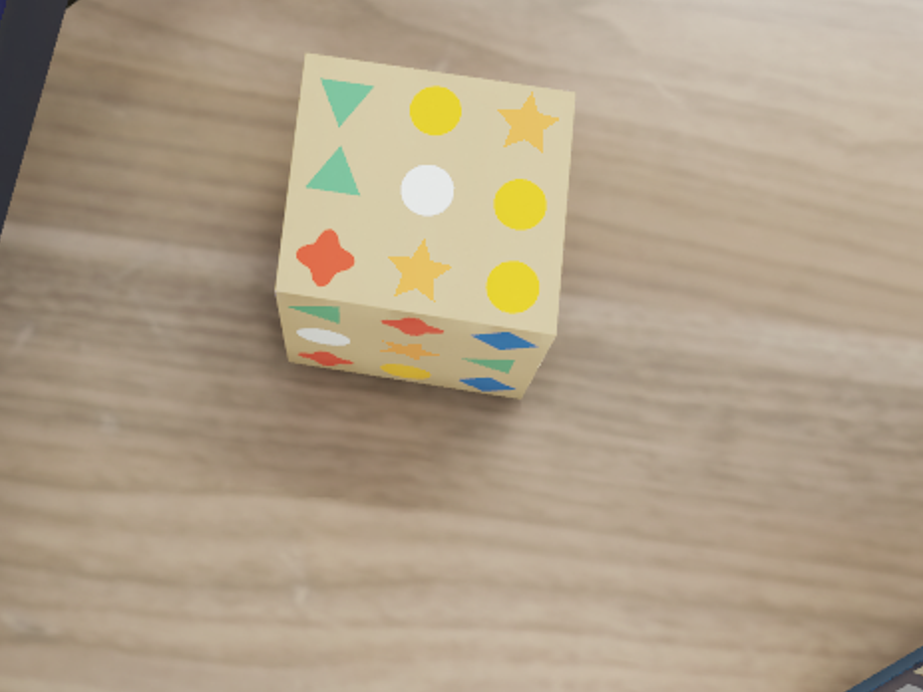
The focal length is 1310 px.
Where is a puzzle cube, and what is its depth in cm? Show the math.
Location: (382, 261)
Opposite edges: (284, 208), (562, 246)
Apparent size = sqrt((562 - 284)**2 + (246 - 208)**2) = 281 px
Actual size ~ 5.9 cm
Distance from the camera = focal length * actual size / apparent size = 1310 * 5.9 / 281 = 27.5 cm
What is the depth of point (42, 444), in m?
0.33
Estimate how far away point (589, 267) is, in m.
0.34
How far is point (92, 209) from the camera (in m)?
0.34
